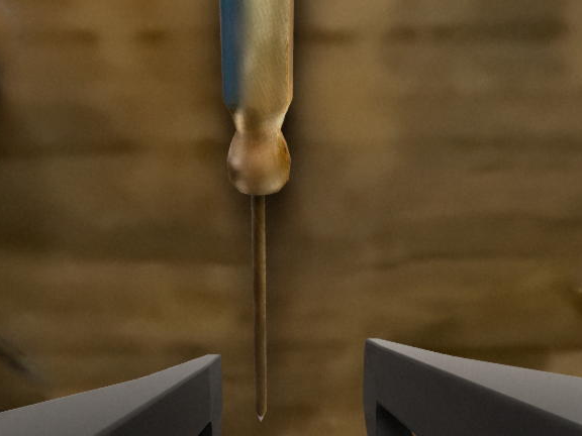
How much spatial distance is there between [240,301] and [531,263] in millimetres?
68

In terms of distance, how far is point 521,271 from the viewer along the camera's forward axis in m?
0.12

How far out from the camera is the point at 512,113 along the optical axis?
0.368 feet

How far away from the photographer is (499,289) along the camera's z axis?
127mm

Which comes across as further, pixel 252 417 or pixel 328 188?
pixel 252 417

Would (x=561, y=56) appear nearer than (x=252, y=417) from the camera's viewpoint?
Yes

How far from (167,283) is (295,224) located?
0.03 m

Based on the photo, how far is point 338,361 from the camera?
0.13 m

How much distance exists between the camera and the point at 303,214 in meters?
0.12

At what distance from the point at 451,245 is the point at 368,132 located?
0.03 meters

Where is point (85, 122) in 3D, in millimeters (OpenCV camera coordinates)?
(-43, -20, 112)

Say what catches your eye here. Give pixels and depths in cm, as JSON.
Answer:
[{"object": "small screwdriver", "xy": [254, 56], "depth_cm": 9.4}]

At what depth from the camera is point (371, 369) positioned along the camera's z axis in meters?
0.10

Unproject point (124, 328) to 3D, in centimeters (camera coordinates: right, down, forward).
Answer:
(-4.0, 2.7, 13.0)

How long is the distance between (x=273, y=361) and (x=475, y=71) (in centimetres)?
8.1

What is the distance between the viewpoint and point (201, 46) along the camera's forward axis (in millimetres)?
107

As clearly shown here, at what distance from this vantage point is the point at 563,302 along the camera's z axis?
129 millimetres
